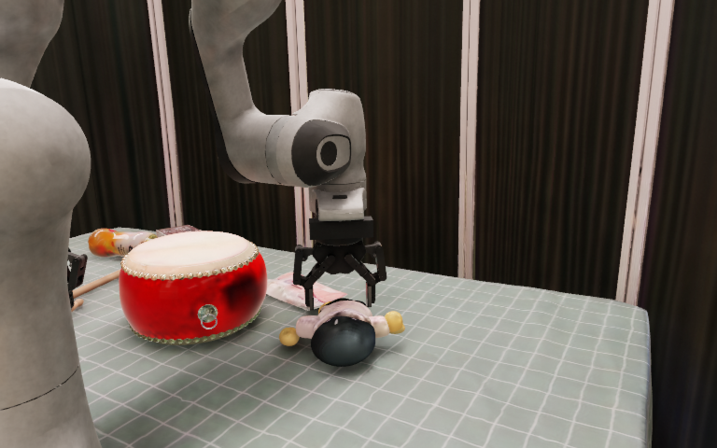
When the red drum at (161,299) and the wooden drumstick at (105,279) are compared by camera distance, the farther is the wooden drumstick.
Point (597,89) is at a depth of 39.8 inches.
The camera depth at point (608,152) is 39.8 inches.
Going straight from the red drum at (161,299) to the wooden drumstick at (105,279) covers 15.2 inches.
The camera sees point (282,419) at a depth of 25.5 inches.
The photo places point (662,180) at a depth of 36.3 inches.
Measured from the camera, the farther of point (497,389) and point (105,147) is point (105,147).
